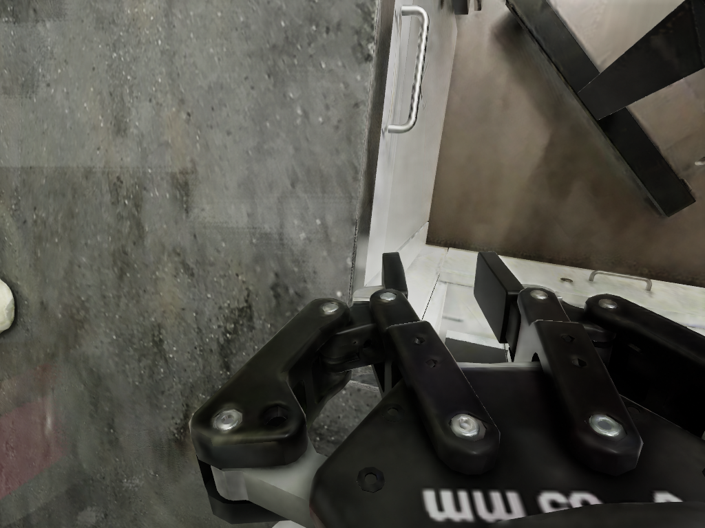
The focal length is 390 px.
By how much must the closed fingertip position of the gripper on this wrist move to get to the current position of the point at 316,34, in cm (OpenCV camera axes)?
(-6.0, -15.3, 8.4)

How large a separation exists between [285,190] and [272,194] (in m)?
0.01

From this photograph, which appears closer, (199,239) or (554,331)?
(554,331)

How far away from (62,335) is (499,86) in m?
1.03

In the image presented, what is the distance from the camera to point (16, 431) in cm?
45.3

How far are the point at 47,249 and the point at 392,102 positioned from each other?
1.202 ft

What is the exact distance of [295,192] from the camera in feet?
0.93

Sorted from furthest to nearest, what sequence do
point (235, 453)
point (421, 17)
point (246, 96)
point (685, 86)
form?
point (685, 86), point (421, 17), point (246, 96), point (235, 453)

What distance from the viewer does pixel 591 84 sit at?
763 millimetres

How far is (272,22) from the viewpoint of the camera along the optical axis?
10.31 inches

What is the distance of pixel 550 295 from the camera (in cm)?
12.3

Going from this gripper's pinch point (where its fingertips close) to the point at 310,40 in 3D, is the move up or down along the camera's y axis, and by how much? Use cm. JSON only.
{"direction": "up", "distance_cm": 15.0}

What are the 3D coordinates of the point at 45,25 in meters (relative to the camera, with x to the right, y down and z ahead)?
(-0.249, -0.193, 0.318)

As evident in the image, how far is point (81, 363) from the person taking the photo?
393 mm

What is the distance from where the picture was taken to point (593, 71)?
2.772 ft

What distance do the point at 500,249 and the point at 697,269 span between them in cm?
44.9

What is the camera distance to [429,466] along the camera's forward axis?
72 mm

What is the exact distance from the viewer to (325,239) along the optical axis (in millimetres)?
285

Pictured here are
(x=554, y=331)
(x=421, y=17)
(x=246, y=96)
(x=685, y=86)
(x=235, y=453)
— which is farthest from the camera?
(x=685, y=86)

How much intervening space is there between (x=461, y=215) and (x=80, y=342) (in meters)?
0.92

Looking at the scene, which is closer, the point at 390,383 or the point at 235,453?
the point at 235,453

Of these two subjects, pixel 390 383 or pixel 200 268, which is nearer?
pixel 390 383

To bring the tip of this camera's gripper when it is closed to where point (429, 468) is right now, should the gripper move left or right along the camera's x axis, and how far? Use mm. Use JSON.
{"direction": "left", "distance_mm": 22}

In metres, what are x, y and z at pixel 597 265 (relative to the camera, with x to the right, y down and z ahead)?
(0.631, 0.003, 1.009)

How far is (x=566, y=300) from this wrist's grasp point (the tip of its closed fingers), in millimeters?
637

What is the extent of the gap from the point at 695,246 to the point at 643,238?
11.0 centimetres

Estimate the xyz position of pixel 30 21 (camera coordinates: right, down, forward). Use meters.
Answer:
(-0.263, -0.199, 0.321)
